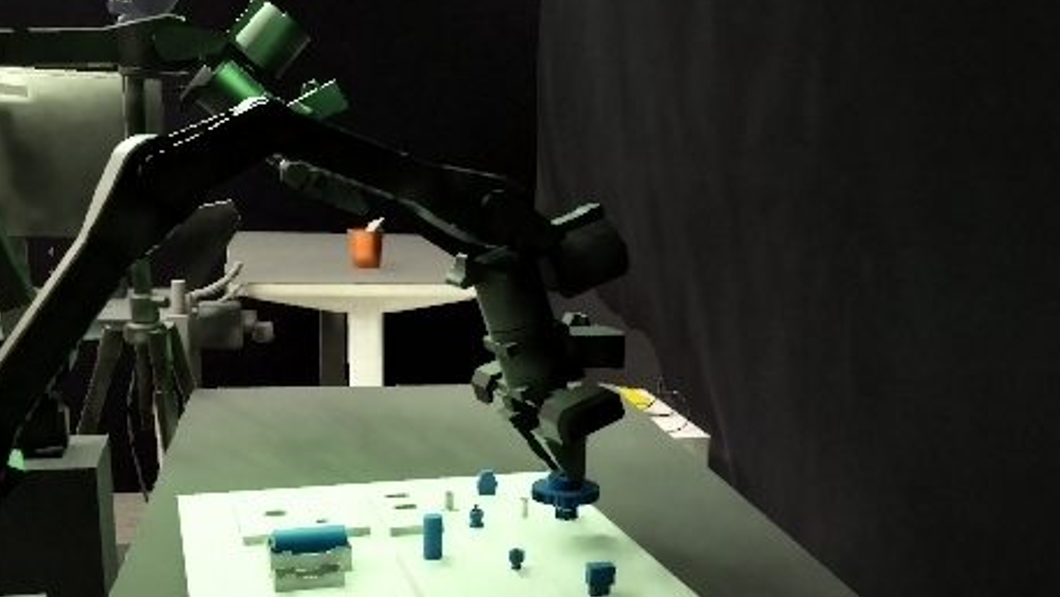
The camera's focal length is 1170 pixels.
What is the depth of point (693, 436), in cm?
241.6
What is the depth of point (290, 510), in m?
1.085
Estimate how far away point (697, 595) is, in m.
0.972
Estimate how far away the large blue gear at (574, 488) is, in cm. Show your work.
True span ≈ 6.2 cm
Opposite edges: (530, 488), (598, 488)
Span in the image = 598 - 530 = 68 px
Distance from the camera = focal length * true span / span in the image = 1170 * 6.2 / 68 = 106.7 cm
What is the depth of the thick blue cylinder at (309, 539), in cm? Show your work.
True span ≈ 6.0 cm
Opposite edges: (271, 543), (346, 537)
Span in the image = sqrt((346 - 271)^2 + (543 - 537)^2) = 75 px
Distance from the camera = focal length * true span / span in the image = 1170 * 6.0 / 75 = 93.6 cm
